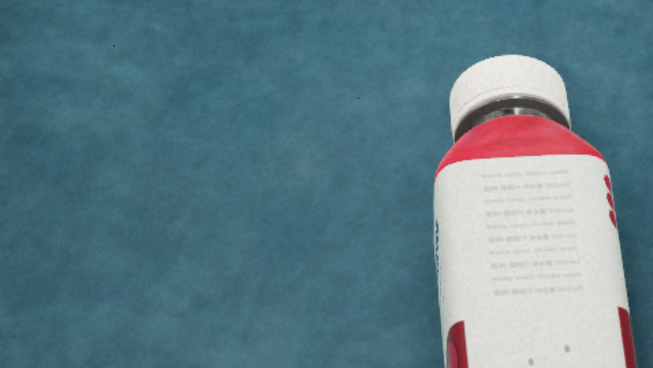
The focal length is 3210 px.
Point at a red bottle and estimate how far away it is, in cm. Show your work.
Position in the image: (545, 216)
Opposite edges: (434, 244), (617, 227)
Size in pixels = sqrt((617 - 434)^2 + (244 - 227)^2) = 184 px
True size: about 5.9 cm
Depth = focal length * true size / size in pixels = 3210 * 5.9 / 184 = 102.9 cm
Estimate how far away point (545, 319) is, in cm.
99.8
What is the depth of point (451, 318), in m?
1.007
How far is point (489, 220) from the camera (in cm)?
102.7
